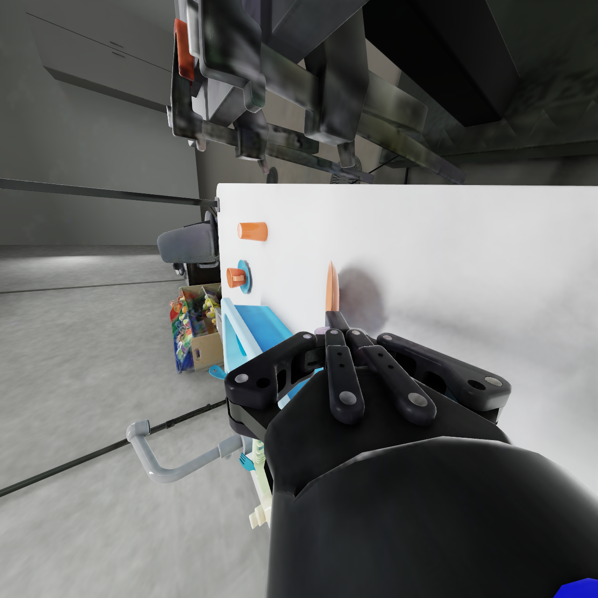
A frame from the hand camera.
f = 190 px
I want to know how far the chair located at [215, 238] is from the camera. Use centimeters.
187.7 centimeters
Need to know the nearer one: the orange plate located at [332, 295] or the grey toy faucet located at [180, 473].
the orange plate
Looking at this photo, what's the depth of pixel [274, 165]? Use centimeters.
157.0 centimeters
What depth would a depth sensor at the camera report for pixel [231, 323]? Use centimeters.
36.4 centimeters
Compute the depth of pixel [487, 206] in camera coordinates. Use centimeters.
13.0 centimeters
